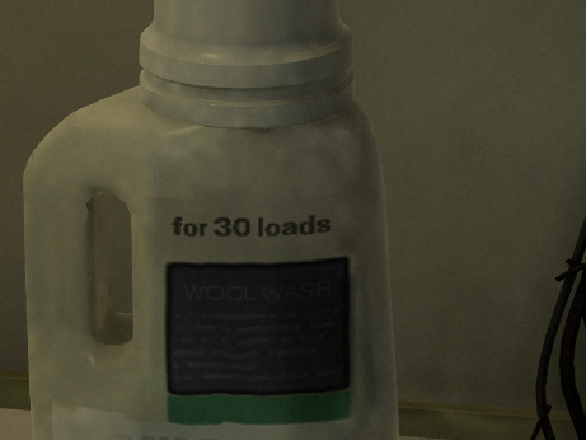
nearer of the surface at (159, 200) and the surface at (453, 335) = the surface at (159, 200)
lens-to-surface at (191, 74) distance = 1.5m
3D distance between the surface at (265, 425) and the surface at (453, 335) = 0.3m
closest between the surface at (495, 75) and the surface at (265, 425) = the surface at (265, 425)
